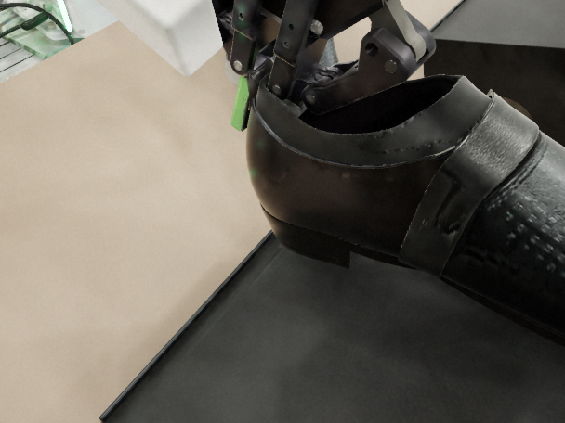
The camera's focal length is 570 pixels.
### Please give distance of the surface at (355, 217) from the surface at (123, 402).
About 151 mm.

### Please give distance of the surface at (488, 138) from the surface at (543, 208).
About 33 mm.

### Please give distance of the surface at (440, 146) from the surface at (242, 401).
About 153 mm.

### What is the depth value of the surface at (488, 138)?
About 218 mm.

### Tell me if the surface at (440, 146) is farther away than the surface at (242, 401).
Nope.

### Tell me how far into the scene the surface at (522, 260) sits, measured from the camera.
About 224 mm.

### Range to the surface at (543, 208)?
About 216 mm.

### Can you tell if the surface at (123, 402) is more than 680 mm away from the camera?
Nope.

